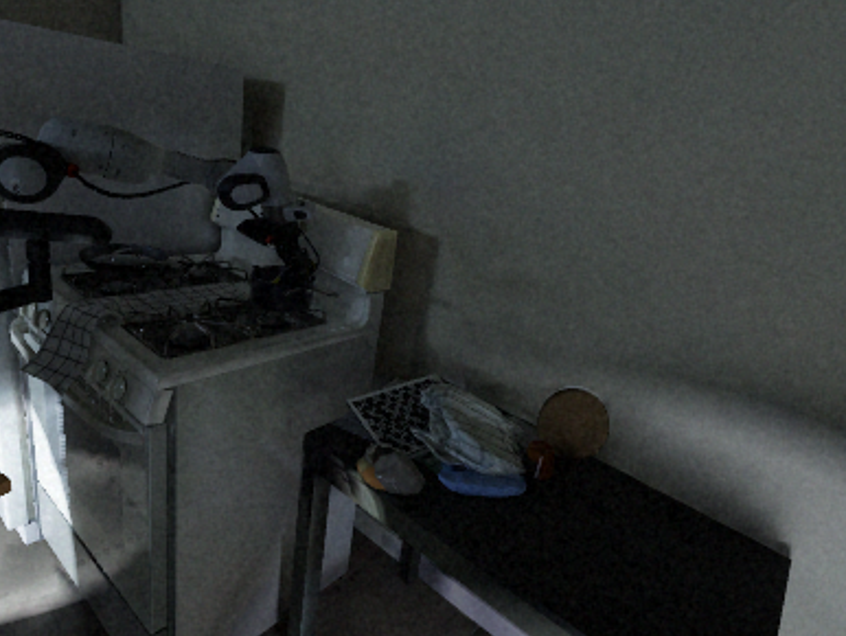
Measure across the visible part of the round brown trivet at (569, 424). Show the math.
Actual size ~ 18.5 cm
Edges: (536, 424), (609, 424)
Apparent size = 609 - 536 = 73 px
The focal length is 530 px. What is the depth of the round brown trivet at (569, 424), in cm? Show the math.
Depth = focal length * actual size / apparent size = 530 * 18.5 / 73 = 134.3 cm
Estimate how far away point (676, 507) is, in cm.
123.5
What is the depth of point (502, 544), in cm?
102.4
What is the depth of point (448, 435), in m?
1.28
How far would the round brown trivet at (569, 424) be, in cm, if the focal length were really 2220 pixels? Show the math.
Depth = focal length * actual size / apparent size = 2220 * 18.5 / 73 = 562.6 cm
